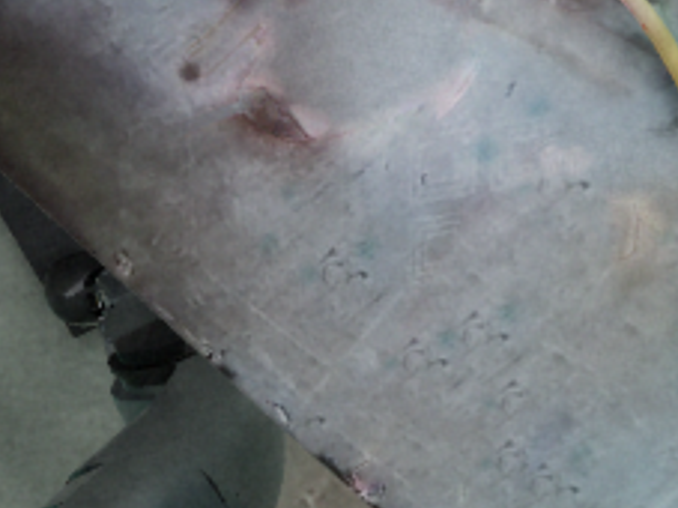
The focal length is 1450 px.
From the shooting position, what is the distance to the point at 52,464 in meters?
1.327

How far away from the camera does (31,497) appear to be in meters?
1.333

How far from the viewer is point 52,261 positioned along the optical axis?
1.266m

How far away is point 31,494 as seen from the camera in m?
1.332

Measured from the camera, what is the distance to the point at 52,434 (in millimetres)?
1318

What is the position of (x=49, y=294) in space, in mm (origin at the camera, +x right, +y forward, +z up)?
(-246, 1241, -34)

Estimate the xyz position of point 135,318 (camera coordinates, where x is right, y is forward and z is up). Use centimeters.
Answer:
(-14.2, 101.8, -4.5)

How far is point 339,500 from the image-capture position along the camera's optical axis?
137.8 centimetres

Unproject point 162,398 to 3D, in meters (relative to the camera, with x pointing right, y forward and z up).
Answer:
(-0.102, 0.845, -0.084)

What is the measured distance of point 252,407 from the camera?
2.671 feet

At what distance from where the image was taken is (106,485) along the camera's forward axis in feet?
2.355

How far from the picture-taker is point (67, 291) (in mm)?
1225
